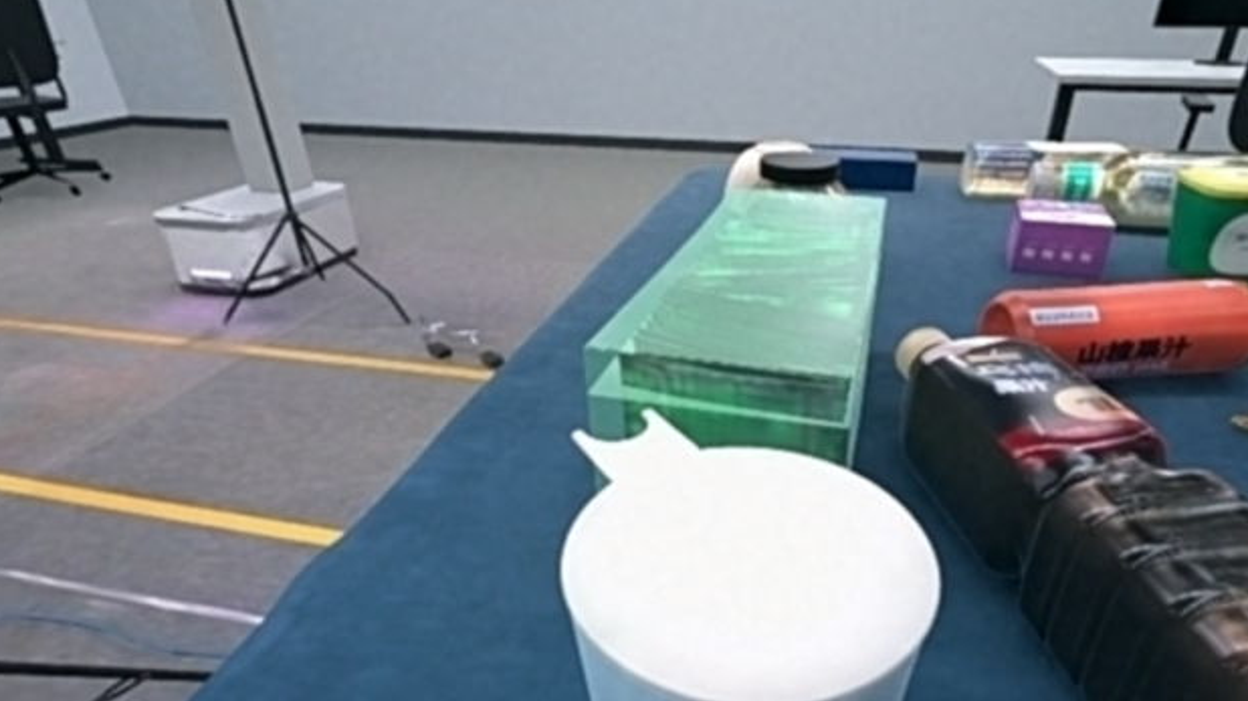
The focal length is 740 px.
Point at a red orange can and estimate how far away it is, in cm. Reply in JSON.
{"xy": [1093, 328], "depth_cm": 41.3}
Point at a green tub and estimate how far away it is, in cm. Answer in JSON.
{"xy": [1212, 229], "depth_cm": 56.8}
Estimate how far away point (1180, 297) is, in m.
0.423
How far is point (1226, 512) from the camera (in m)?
0.232
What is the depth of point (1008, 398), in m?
0.295
